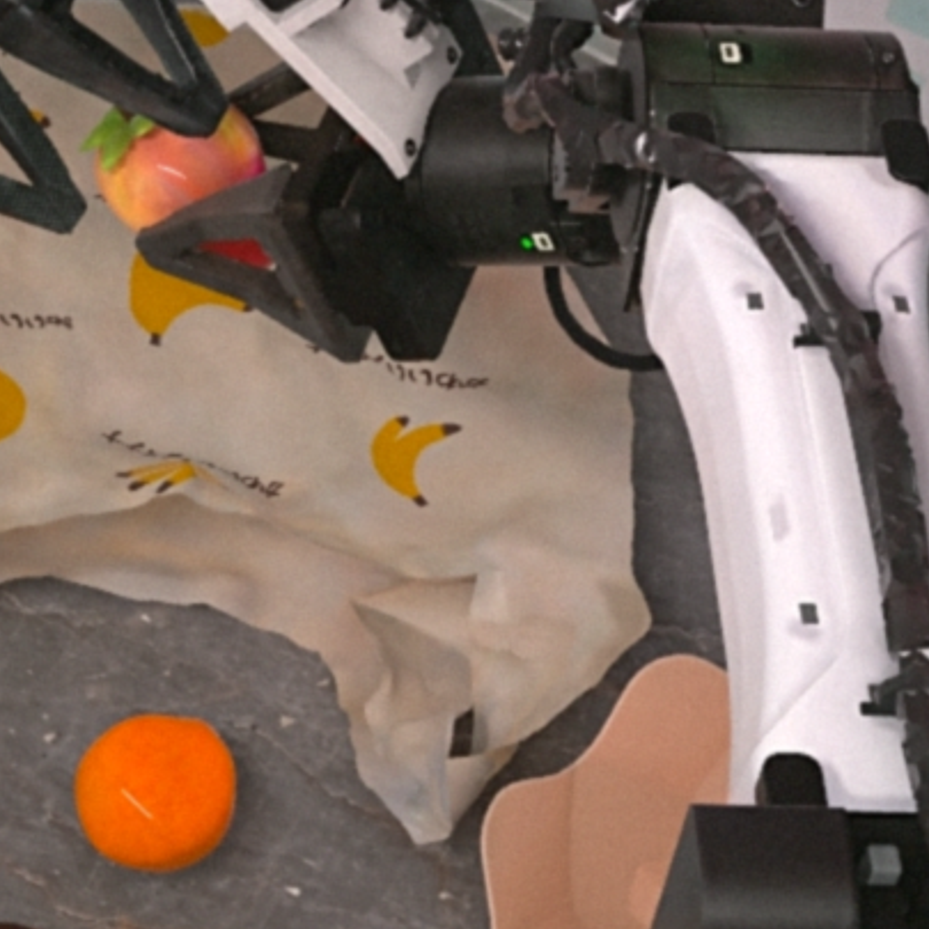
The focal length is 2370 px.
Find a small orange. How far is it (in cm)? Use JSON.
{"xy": [125, 785], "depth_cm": 88.3}
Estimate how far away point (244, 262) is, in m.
0.752
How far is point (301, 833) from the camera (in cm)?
92.5
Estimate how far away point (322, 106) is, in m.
1.114
